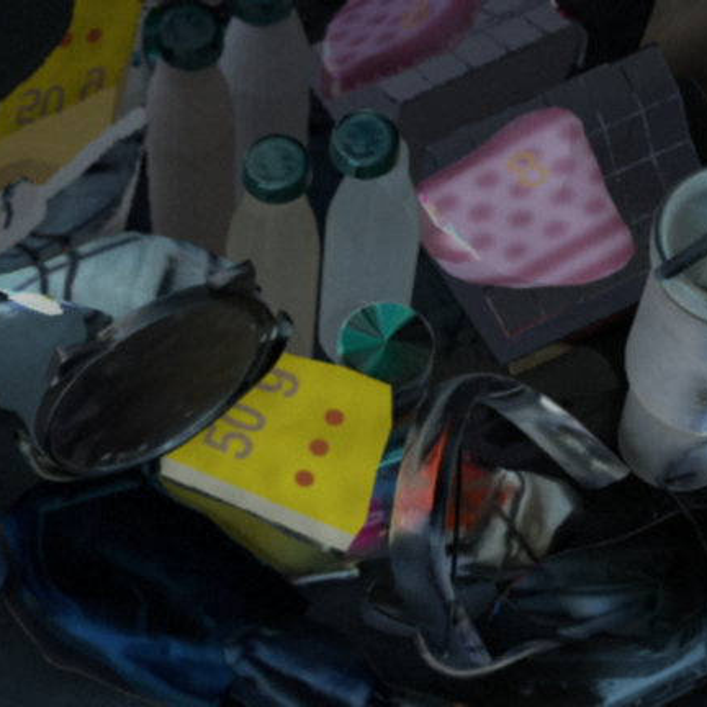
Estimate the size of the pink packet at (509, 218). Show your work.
Real size ≈ 12.6 cm
Edges: (430, 254), (603, 178)
Size in the image = √((603 − 430)² + (254 − 178)²) = 189 px
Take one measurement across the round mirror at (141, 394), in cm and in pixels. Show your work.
Real size ≈ 17.9 cm
Edges: (23, 454), (291, 320)
Size in the image = √((291 − 23)² + (454 − 320)²) = 300 px
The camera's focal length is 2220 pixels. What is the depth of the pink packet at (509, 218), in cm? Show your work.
Depth = focal length × real size ÷ size in the image = 2220 × 12.6 ÷ 189 = 148.0 cm
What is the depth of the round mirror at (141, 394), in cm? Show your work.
Depth = focal length × real size ÷ size in the image = 2220 × 17.9 ÷ 300 = 132.5 cm
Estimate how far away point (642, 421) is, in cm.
144.7
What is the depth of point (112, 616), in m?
1.397
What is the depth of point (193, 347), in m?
1.298
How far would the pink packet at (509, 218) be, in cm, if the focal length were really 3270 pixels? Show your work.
Depth = focal length × real size ÷ size in the image = 3270 × 12.6 ÷ 189 = 218.0 cm
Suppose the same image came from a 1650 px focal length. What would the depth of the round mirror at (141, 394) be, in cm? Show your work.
Depth = focal length × real size ÷ size in the image = 1650 × 17.9 ÷ 300 = 98.4 cm
